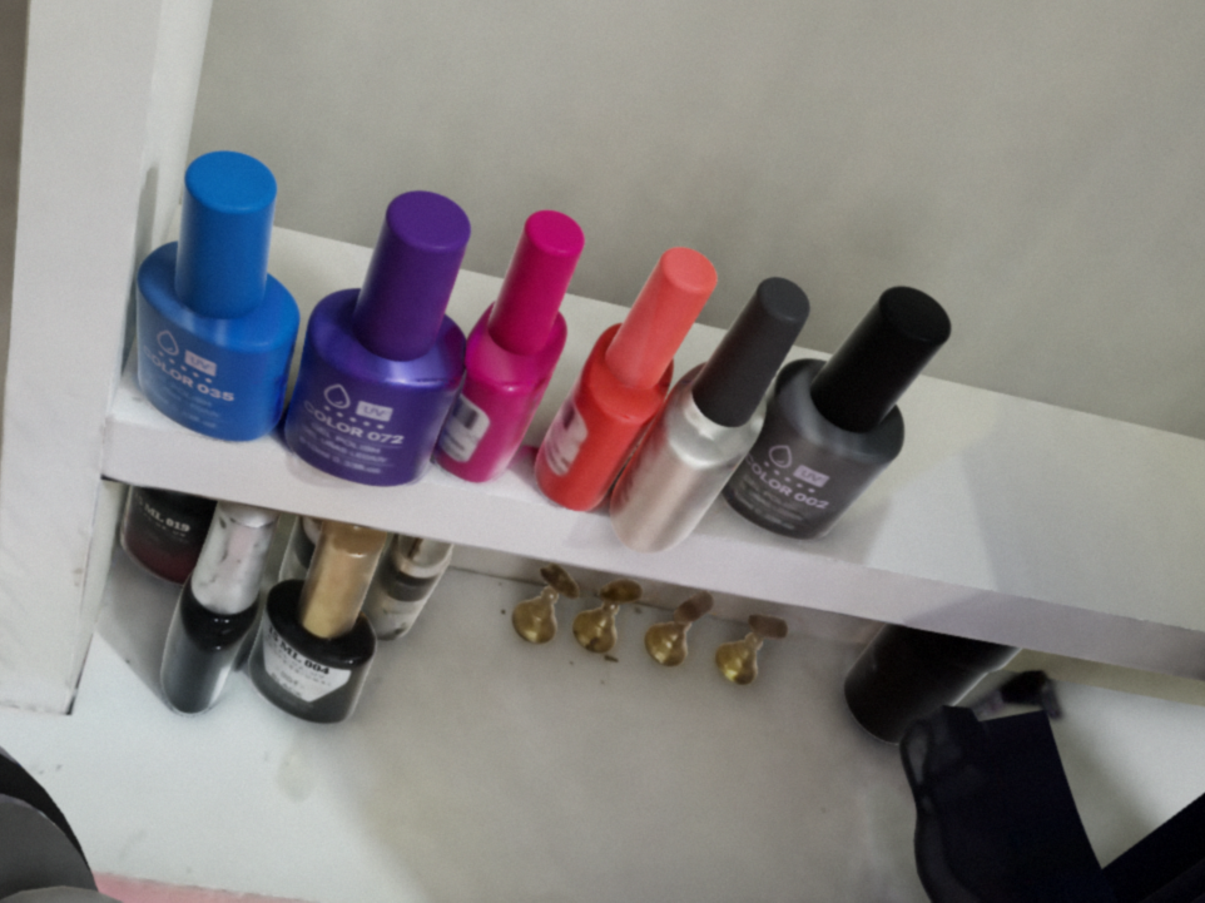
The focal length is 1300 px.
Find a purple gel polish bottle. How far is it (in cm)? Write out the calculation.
Location: (332, 425)
Edges: (299, 368), (447, 412)
Apparent size = sqrt((447 - 299)**2 + (412 - 368)**2) = 154 px
Real size ~ 3.1 cm
Distance from the camera = focal length * real size / apparent size = 1300 * 3.1 / 154 = 26.2 cm
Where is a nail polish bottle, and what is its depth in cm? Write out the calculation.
Location: (214, 643)
Edges: (167, 633), (235, 657)
Apparent size = sqrt((235 - 167)**2 + (657 - 633)**2) = 72 px
Real size ~ 2.0 cm
Distance from the camera = focal length * real size / apparent size = 1300 * 2.0 / 72 = 36.1 cm
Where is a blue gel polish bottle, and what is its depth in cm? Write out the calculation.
Location: (231, 381)
Edges: (136, 328), (291, 358)
Apparent size = sqrt((291 - 136)**2 + (358 - 328)**2) = 158 px
Real size ~ 3.1 cm
Distance from the camera = focal length * real size / apparent size = 1300 * 3.1 / 158 = 25.5 cm
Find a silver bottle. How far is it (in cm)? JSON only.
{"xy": [655, 507], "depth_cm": 27.8}
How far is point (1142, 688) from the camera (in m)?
0.471
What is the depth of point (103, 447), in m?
0.276
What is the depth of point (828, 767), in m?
0.410
